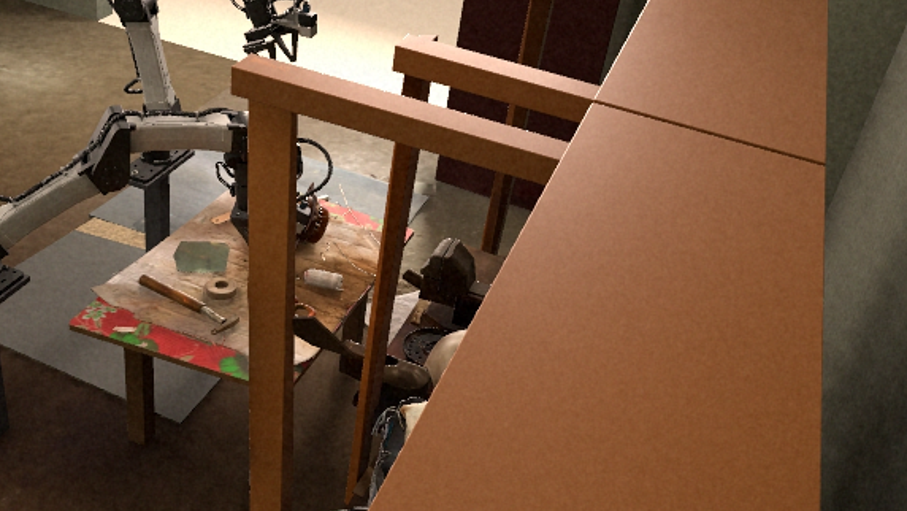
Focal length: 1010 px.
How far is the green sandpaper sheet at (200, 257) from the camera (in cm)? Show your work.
True span ≈ 10.7 cm
Endpoints: (173, 257), (227, 257)
Span in pixels = 227 − 173 = 54 px
Distance from the camera = focal length × true span ÷ span in pixels = 1010 × 10.7 ÷ 54 = 200.1 cm
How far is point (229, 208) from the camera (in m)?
2.229
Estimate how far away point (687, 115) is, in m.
1.396
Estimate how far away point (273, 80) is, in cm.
132.9
